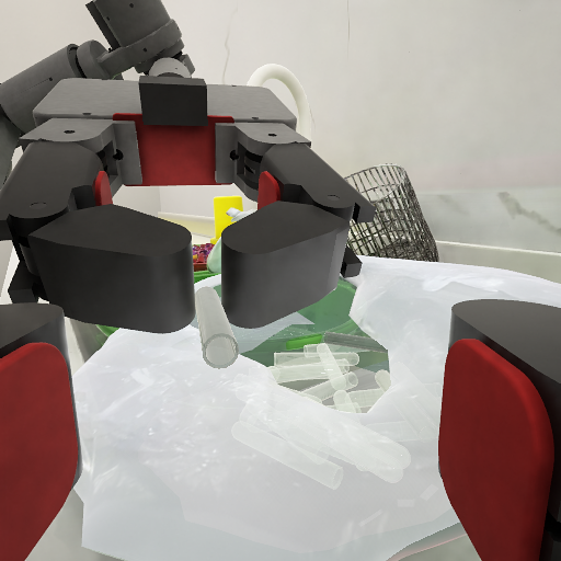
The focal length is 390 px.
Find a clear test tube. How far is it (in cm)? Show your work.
Pixel: (214, 327)
Edges: (199, 329), (229, 324)
Size in the image = sqrt((229 - 199)^2 + (329 - 324)^2) = 30 px
Physical size: about 1.1 cm
Distance = focal length * physical size / size in the image = 390 * 1.1 / 30 = 14.3 cm
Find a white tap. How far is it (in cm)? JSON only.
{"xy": [271, 68], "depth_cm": 61.6}
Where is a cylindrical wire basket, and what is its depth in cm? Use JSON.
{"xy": [407, 182], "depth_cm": 52.4}
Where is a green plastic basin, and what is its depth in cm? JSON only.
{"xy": [312, 339], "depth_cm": 37.3}
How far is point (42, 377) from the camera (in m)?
0.07
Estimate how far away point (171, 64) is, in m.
0.41
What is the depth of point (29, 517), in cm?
6.7
